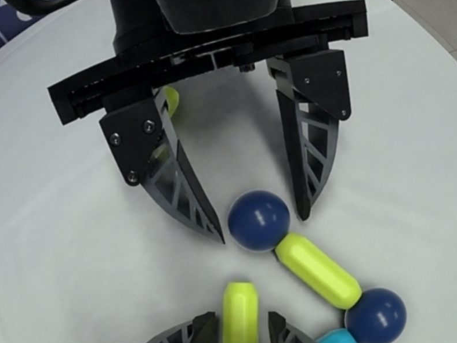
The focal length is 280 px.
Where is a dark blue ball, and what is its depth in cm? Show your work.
Pixel: (258, 221)
Edges: (236, 242), (280, 198)
Span in pixels = sqrt((280 - 236)^2 + (242 - 198)^2) = 62 px
Actual span: about 3.3 cm
Distance = focal length * actual span / span in pixels = 280 * 3.3 / 62 = 14.9 cm
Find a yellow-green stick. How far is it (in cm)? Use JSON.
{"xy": [242, 304], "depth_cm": 12.9}
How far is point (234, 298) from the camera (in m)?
0.131
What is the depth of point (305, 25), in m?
0.112
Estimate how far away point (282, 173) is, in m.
0.184
